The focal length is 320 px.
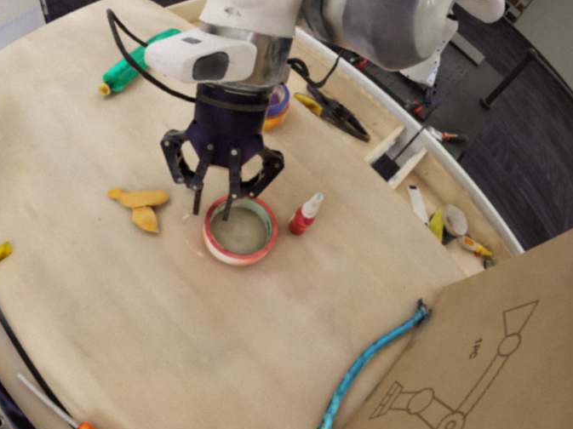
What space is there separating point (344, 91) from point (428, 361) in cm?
67.7

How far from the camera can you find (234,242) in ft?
1.338

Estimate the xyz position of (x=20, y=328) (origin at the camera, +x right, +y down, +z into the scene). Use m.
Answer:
(-0.329, 0.138, 0.274)

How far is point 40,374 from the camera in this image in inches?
10.24

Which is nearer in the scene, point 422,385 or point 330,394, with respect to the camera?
point 422,385

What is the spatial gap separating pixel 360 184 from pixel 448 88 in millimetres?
757

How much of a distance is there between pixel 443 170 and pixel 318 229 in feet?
1.505

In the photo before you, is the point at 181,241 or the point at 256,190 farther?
the point at 181,241

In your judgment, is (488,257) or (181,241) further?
(488,257)

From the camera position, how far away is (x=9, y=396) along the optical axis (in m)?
0.230

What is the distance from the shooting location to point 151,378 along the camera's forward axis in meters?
0.305

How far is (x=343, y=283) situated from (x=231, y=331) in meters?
0.167

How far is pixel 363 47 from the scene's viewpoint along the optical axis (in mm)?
238

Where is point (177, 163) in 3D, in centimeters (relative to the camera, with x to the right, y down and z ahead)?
(-11.8, -5.7, 32.8)

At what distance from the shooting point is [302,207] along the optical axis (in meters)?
0.398

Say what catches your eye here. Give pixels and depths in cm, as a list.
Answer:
- red tape roll (237, 260): 37.8 cm

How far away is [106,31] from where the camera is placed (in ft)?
1.760

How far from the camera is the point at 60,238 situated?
34.0 cm
